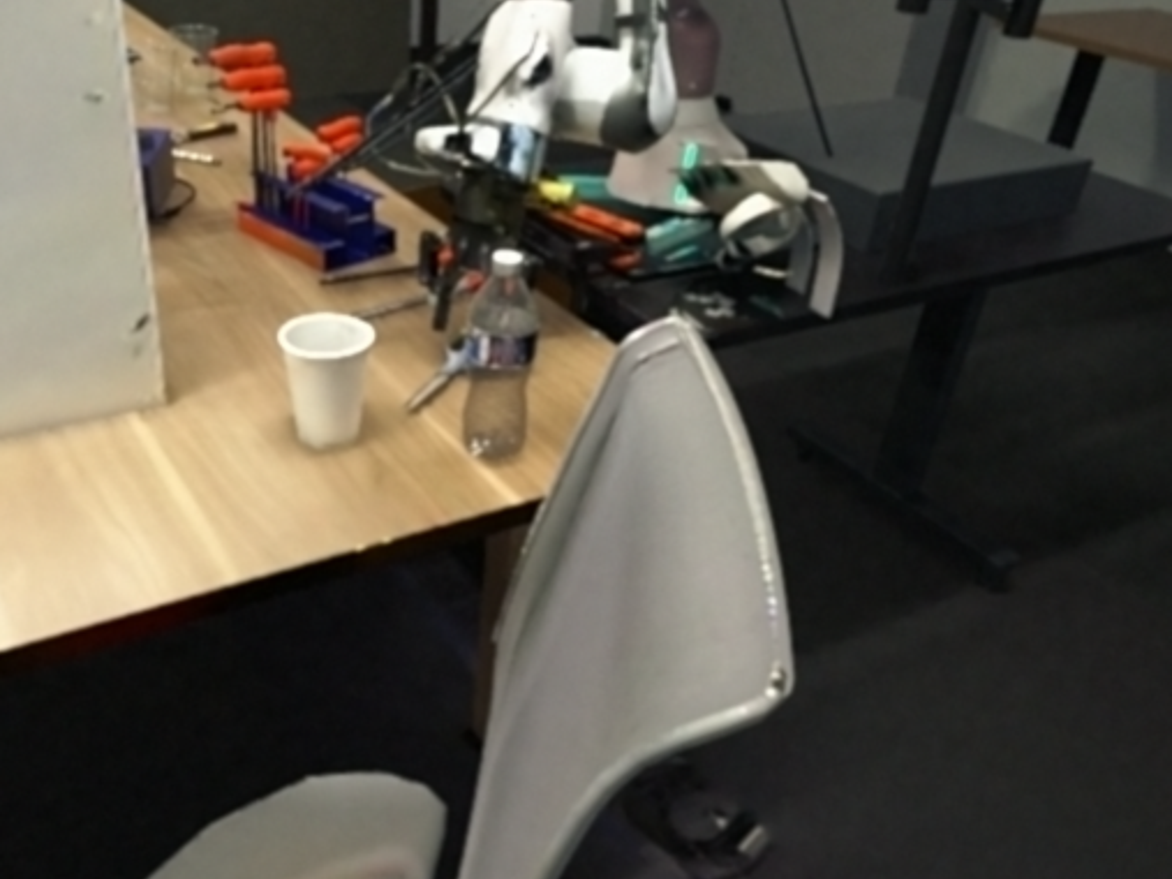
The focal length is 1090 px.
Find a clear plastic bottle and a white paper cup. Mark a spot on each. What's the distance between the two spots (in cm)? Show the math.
Clear plastic bottle: pixel (507, 366), depth ≈ 99.5 cm
White paper cup: pixel (334, 389), depth ≈ 101.8 cm
Difference across the image ≈ 16.3 cm
Depth difference = 101.8 - 99.5 = 2.3 cm
Distance = √(difference across the image² + depth difference²) = √(16.3² + 2.3²) = 16.5 cm
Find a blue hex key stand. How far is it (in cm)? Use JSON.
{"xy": [352, 218], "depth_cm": 146.5}
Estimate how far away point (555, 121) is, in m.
1.17
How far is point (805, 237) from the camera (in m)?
1.35
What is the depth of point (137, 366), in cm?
107.2
